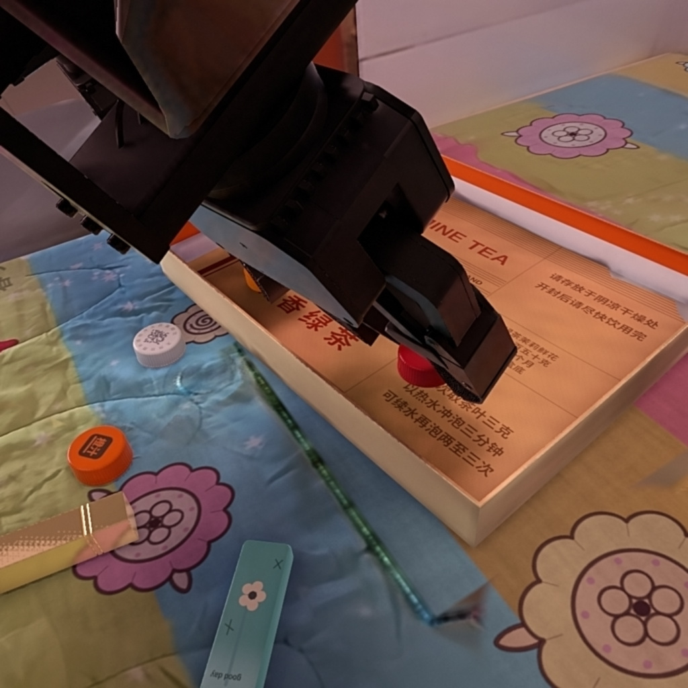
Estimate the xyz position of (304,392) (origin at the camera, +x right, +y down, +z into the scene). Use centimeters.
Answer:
(-2.3, 2.8, 34.8)

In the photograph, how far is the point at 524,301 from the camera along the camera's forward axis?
400 mm

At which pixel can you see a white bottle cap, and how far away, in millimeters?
(166,351), 377 millimeters

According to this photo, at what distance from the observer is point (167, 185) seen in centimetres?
14.1

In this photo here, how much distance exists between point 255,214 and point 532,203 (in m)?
0.336

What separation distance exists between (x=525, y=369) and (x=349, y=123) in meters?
0.229

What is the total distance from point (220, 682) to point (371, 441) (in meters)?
0.125

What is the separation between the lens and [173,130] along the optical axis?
0.252ft

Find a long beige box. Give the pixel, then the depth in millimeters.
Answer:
(111,514), 284 millimeters

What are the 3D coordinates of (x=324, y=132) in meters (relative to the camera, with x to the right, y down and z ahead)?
(-0.005, -0.056, 0.162)

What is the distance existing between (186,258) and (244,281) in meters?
0.057

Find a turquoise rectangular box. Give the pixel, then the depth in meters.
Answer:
[257,582], 0.262 meters

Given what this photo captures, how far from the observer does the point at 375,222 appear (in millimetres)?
189

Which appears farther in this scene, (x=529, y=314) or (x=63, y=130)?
(x=63, y=130)

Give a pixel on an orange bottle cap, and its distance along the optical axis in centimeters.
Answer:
(105, 459), 31.5 centimeters

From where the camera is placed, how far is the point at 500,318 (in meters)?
0.229

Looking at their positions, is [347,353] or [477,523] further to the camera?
[347,353]

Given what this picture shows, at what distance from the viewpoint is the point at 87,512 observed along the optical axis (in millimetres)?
287

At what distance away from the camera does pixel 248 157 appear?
15.3cm

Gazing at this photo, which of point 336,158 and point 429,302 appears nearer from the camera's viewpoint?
point 336,158

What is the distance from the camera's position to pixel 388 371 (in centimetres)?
36.2
